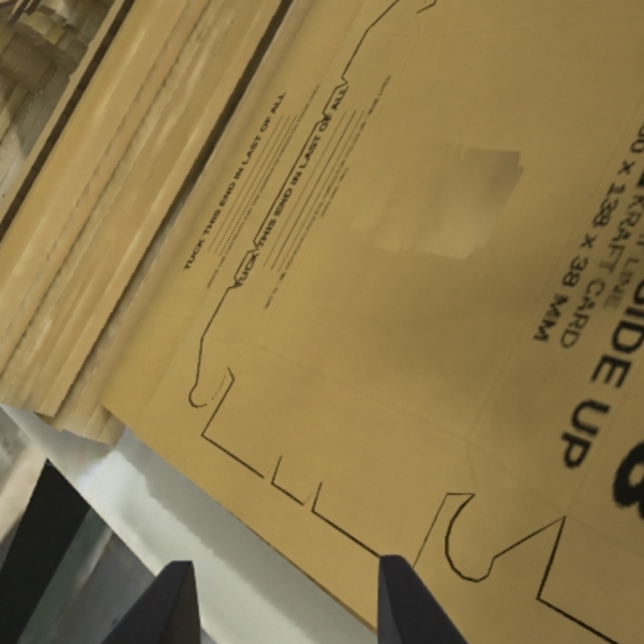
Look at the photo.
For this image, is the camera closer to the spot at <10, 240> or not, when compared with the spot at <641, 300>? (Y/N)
N

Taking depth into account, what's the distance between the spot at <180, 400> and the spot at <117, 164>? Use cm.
The estimated distance from the spot at <117, 164> to the spot at <180, 400> is 13.0 cm.

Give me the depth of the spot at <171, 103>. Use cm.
In camera coordinates, the spot at <171, 103> has a depth of 44.3 cm.

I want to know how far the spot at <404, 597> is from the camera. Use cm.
The distance from the camera to the spot at <404, 597> is 9.5 cm.

